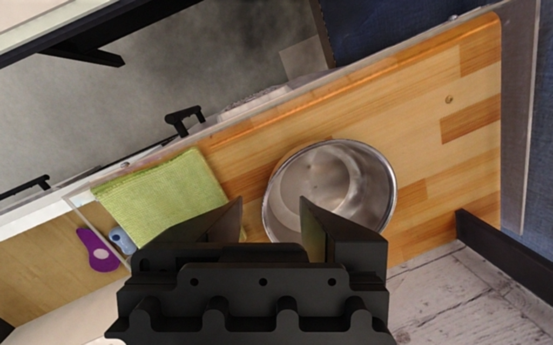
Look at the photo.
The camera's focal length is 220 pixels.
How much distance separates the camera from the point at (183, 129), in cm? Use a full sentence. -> The distance from the camera to the point at (183, 129) is 32.7 cm.
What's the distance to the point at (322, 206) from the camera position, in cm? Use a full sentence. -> The point at (322, 206) has a depth from the camera of 23.4 cm.
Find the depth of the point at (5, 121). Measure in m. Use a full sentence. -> The range from the camera to the point at (5, 121) is 0.620 m.
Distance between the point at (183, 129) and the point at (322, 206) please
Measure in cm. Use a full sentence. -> The direct distance between the point at (183, 129) and the point at (322, 206) works out to 23.2 cm.
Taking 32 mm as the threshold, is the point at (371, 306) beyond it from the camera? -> yes
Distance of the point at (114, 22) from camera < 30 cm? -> no
